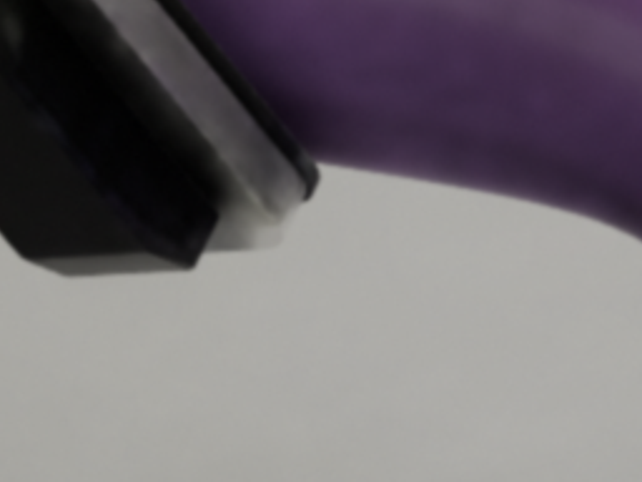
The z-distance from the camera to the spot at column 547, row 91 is 54.8 centimeters.
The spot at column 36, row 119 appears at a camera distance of 53.7 centimeters.
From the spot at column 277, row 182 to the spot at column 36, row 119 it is 2.2 centimeters.
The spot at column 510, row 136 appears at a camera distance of 54.9 centimeters.
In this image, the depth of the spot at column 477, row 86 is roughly 54.9 centimeters.
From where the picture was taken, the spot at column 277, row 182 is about 55.0 centimeters away.
